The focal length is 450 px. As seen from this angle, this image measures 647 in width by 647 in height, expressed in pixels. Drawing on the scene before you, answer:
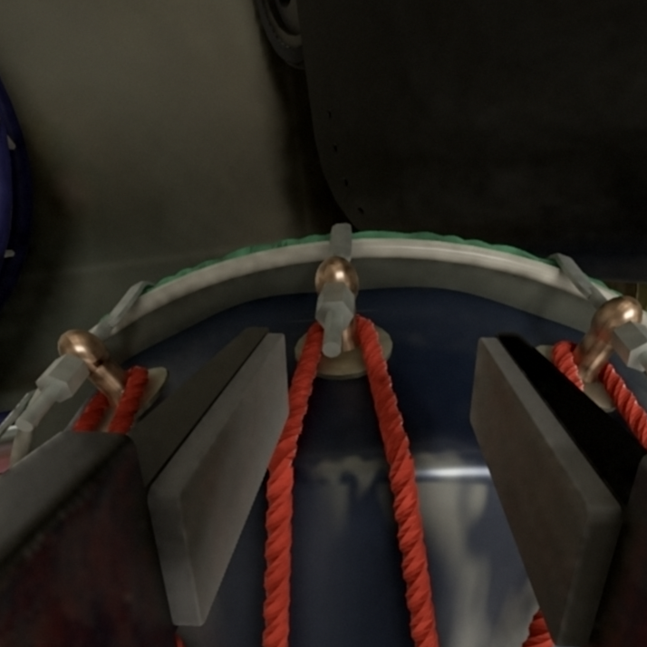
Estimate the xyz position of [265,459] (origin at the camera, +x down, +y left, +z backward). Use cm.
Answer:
(2.3, 0.9, -7.1)

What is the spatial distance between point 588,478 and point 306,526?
83 mm

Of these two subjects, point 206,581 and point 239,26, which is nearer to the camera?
point 206,581

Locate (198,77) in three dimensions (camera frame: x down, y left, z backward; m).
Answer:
(-0.231, 0.116, -0.472)

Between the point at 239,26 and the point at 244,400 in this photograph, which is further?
the point at 239,26

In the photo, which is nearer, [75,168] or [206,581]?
[206,581]

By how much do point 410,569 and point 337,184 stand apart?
0.342 metres

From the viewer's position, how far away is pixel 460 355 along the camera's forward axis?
0.140 metres

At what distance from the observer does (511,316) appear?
0.568ft

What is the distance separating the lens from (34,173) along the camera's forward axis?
0.426 meters

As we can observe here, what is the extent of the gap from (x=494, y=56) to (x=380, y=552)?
22.4 cm

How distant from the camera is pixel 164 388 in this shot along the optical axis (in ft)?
0.519

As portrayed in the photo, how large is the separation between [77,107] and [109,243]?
115 millimetres

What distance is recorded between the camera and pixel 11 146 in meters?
0.358

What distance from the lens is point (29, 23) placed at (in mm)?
413

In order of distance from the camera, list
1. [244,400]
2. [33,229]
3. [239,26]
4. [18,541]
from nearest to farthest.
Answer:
1. [18,541]
2. [244,400]
3. [33,229]
4. [239,26]

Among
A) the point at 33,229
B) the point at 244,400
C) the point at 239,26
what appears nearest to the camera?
the point at 244,400

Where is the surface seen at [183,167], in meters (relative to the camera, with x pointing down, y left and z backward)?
(-0.149, 0.134, -0.476)

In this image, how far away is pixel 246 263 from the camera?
17.9 centimetres

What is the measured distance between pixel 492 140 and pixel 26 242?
37.9cm

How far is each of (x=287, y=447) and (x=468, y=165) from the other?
0.701 feet

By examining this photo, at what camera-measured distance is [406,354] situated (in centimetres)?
14.2

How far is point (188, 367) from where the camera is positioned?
16.2cm
